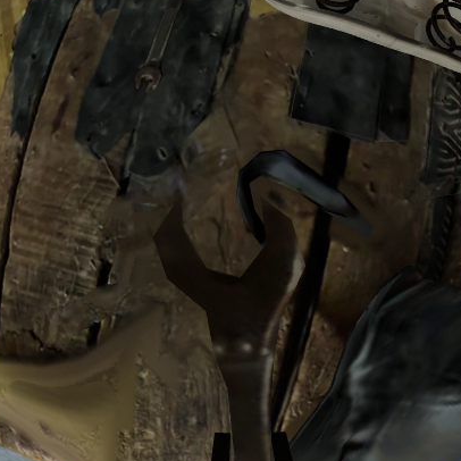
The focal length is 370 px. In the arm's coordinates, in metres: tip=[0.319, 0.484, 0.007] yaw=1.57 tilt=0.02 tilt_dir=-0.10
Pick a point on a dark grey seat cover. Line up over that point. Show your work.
Dark grey seat cover: pixel (393, 366)
Spot straight below the gripper: (247, 380)
Error right in the image: about 0.113 m
Error up in the image: about 0.009 m
Image right, in the arm's axes = (cos(yaw), sin(yaw)) = (cos(1.57), sin(1.57)) = (0.001, 1.000)
Image up, in the arm's axes = (-sin(yaw), cos(yaw)) = (-1.000, 0.001)
Move = error right * image right + error up * image up = 0.113 * (0.001, 1.000) + 0.009 * (-1.000, 0.001) = (-0.009, 0.113) m
Target = tip + move = (0.319, 0.484) + (-0.009, 0.113) = (0.310, 0.597) m
Distance to move = sqrt((-0.009)^2 + 0.113^2) = 0.113 m
Lined up already (within 0.02 m)? 0.113 >= 0.02, so no
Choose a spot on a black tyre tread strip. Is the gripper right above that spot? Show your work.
Black tyre tread strip: pixel (447, 136)
Spot straight below the gripper: (247, 380)
Error right in the image: about 0.164 m
Error up in the image: about 0.191 m
Image right, in the arm's axes = (cos(yaw), sin(yaw)) = (cos(1.57), sin(1.57)) = (0.001, 1.000)
Image up, in the arm's axes = (-sin(yaw), cos(yaw)) = (-1.000, 0.001)
Move = error right * image right + error up * image up = 0.164 * (0.001, 1.000) + 0.191 * (-1.000, 0.001) = (-0.191, 0.164) m
Target = tip + move = (0.319, 0.484) + (-0.191, 0.164) = (0.128, 0.648) m
Distance to move = sqrt((-0.191)^2 + 0.164^2) = 0.252 m
Lined up (within 0.02 m)? 0.252 >= 0.02, so no
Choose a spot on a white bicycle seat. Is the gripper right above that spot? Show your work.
White bicycle seat: pixel (437, 30)
Spot straight below the gripper: (247, 380)
Error right in the image: about 0.144 m
Error up in the image: about 0.265 m
Image right, in the arm's axes = (cos(yaw), sin(yaw)) = (cos(1.57), sin(1.57)) = (0.001, 1.000)
Image up, in the arm's axes = (-sin(yaw), cos(yaw)) = (-1.000, 0.001)
Move = error right * image right + error up * image up = 0.144 * (0.001, 1.000) + 0.265 * (-1.000, 0.001) = (-0.265, 0.144) m
Target = tip + move = (0.319, 0.484) + (-0.265, 0.144) = (0.054, 0.628) m
Distance to move = sqrt((-0.265)^2 + 0.144^2) = 0.302 m
Lined up (within 0.02 m)? 0.302 >= 0.02, so no
